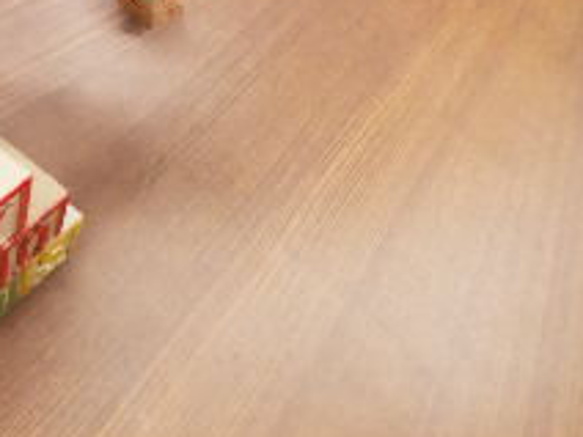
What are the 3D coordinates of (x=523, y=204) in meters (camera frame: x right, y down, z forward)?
(0.134, -0.012, 0.382)

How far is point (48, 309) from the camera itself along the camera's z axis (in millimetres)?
217

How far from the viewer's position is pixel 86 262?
0.764 ft

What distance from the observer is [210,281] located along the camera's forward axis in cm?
25.5

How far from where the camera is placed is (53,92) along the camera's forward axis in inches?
10.52

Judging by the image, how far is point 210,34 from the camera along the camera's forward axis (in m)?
0.338

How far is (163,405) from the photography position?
0.722ft

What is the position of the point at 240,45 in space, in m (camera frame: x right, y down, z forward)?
(-0.035, -0.107, 0.345)

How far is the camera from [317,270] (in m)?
0.285

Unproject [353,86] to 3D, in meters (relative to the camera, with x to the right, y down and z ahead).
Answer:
(0.033, -0.085, 0.371)

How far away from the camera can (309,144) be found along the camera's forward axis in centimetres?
32.7

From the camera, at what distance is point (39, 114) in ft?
0.845
